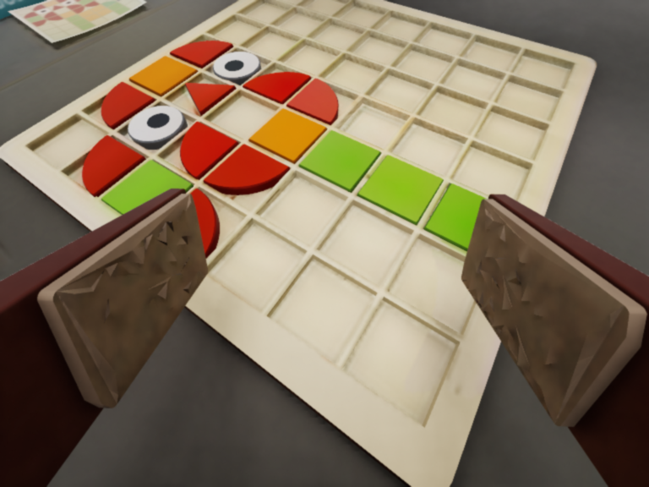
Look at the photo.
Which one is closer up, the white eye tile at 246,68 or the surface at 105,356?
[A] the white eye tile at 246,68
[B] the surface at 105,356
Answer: B
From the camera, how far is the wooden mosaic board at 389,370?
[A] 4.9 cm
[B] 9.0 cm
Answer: B
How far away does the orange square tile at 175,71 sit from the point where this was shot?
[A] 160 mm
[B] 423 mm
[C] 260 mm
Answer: A
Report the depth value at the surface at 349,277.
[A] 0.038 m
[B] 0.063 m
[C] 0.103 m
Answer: C
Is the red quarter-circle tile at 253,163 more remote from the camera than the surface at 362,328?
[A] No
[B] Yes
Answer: B
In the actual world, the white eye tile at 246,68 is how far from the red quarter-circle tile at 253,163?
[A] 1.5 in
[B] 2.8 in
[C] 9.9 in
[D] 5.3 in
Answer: B
